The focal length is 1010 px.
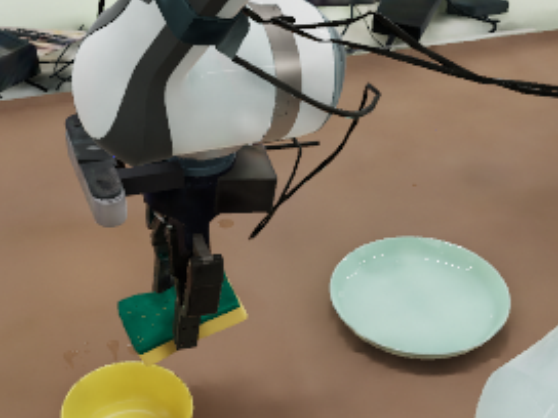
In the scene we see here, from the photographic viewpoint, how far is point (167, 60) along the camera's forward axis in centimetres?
56.6

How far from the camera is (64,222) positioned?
1.205 metres

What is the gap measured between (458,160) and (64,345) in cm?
56.6

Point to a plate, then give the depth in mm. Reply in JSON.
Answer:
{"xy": [472, 306], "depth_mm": 1086}

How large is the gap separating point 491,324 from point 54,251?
493mm

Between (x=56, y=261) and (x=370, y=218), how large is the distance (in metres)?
0.373

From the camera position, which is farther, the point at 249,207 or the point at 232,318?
the point at 232,318

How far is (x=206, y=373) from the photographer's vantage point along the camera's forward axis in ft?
3.307

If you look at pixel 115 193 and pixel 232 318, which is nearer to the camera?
pixel 115 193

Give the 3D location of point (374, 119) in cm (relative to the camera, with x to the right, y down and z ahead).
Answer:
(12.9, -12.1, 139.2)

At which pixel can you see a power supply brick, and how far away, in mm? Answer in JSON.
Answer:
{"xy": [5, 56], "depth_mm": 1426}

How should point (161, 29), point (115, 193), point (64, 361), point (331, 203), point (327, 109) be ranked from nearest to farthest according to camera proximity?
point (161, 29), point (327, 109), point (115, 193), point (64, 361), point (331, 203)

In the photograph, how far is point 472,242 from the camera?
1.180 metres

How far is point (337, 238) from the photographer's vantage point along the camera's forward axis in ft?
3.883

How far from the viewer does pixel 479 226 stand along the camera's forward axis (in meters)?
1.204

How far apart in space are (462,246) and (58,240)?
18.40 inches

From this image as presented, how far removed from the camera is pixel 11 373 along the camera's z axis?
1003 mm

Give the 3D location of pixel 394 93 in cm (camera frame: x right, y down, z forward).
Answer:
(16.3, -16.4, 145.0)

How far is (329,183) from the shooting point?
1.272 metres

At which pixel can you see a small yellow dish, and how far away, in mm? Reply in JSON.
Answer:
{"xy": [134, 408], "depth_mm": 962}
